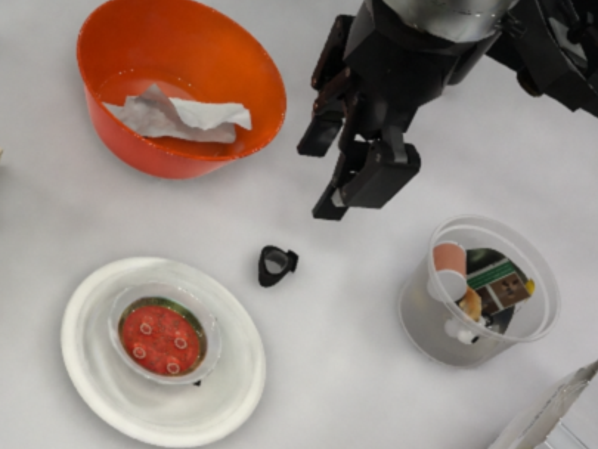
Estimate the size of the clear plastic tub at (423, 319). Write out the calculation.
True size ≈ 12.3 cm
Opposite edges: (445, 366), (519, 233)
Size in pixels = √((519 - 445)² + (366 - 233)²) = 152 px
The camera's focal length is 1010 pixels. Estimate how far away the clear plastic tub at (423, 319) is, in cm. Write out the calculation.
Depth = focal length · true size / size in pixels = 1010 · 12.3 / 152 = 81.7 cm
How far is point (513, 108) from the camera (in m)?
1.030
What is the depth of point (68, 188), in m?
0.787
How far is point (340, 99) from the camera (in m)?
0.699
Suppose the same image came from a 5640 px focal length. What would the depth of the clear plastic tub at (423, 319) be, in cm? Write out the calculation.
Depth = focal length · true size / size in pixels = 5640 · 12.3 / 152 = 456.4 cm
